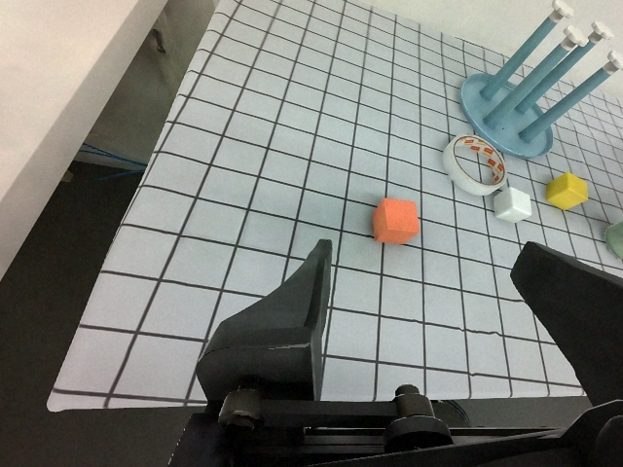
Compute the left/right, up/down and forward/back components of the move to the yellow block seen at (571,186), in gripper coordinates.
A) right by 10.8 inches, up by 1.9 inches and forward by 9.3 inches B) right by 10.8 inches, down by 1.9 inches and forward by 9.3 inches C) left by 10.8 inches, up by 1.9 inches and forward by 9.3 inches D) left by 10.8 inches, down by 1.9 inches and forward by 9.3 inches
B
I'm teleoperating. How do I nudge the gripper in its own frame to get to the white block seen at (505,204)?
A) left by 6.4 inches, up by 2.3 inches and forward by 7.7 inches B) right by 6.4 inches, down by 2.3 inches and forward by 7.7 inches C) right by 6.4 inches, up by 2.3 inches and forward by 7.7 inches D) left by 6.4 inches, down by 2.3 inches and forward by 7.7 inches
B
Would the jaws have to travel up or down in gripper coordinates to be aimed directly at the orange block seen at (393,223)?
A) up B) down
B
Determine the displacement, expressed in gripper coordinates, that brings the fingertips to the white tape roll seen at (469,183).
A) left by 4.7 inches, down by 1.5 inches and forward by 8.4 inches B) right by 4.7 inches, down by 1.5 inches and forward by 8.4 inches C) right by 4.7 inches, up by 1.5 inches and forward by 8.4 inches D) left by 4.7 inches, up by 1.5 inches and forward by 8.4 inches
B
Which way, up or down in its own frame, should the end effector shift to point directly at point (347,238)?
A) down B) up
A
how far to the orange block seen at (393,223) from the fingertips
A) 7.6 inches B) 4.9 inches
B
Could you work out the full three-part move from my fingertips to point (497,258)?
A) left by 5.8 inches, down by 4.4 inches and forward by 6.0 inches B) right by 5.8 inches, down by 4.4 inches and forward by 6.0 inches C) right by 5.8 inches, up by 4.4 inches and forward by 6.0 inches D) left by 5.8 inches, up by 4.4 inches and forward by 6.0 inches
B
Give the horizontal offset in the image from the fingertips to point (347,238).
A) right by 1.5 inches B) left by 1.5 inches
B
